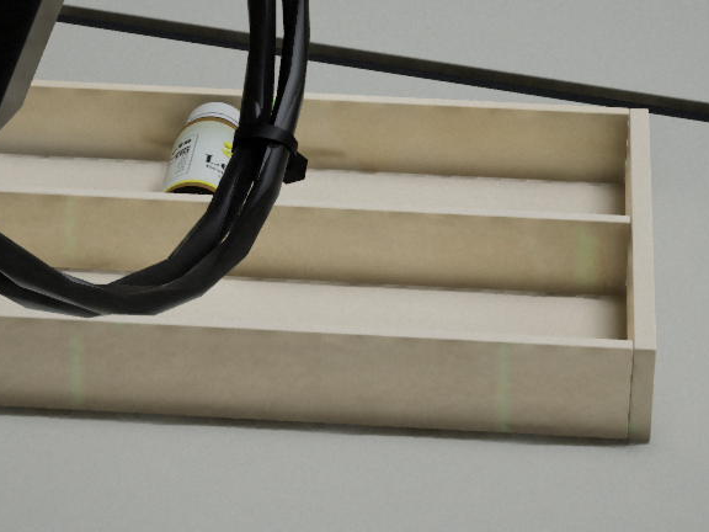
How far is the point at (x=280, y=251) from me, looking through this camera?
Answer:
Estimated at 1.01 m.
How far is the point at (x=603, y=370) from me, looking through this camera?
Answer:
Estimated at 0.92 m.
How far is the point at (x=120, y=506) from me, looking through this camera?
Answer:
Estimated at 0.88 m.
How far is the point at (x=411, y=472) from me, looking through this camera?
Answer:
Estimated at 0.91 m.
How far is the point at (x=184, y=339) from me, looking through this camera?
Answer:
Estimated at 0.92 m.
